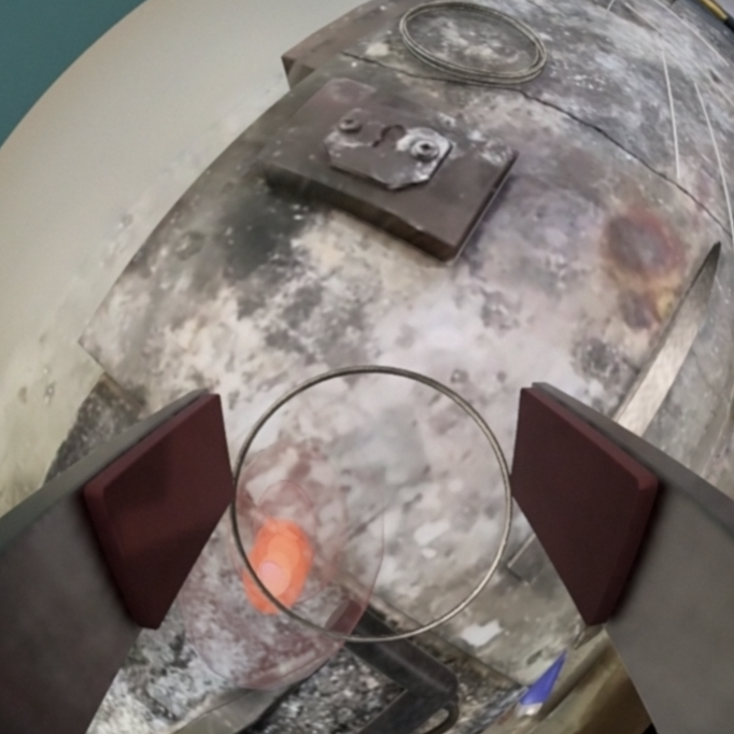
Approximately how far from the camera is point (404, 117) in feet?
0.372

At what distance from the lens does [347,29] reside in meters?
0.146

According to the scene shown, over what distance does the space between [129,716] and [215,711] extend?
54 mm

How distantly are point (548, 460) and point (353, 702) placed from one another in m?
0.116

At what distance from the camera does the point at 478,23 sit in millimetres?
137

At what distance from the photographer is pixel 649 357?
111mm

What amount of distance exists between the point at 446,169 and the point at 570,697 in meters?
0.473

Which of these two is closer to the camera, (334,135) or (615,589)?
(615,589)

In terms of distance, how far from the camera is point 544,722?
274 mm

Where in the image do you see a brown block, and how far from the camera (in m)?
[350,153], 0.109 m

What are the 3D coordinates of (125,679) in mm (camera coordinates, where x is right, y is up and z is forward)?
(-97, -119, 102)

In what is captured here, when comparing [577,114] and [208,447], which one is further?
[577,114]

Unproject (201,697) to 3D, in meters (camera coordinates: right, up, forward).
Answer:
(-0.064, -0.123, 0.104)

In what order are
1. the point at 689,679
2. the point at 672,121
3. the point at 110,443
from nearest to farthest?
the point at 689,679 → the point at 110,443 → the point at 672,121

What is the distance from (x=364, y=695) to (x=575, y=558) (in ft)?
0.355

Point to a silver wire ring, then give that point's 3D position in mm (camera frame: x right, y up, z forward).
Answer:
[465,603], at (22, -51, 75)

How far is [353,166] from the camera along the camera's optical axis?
10.8cm

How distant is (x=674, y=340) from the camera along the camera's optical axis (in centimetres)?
10.7

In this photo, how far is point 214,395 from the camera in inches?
2.91
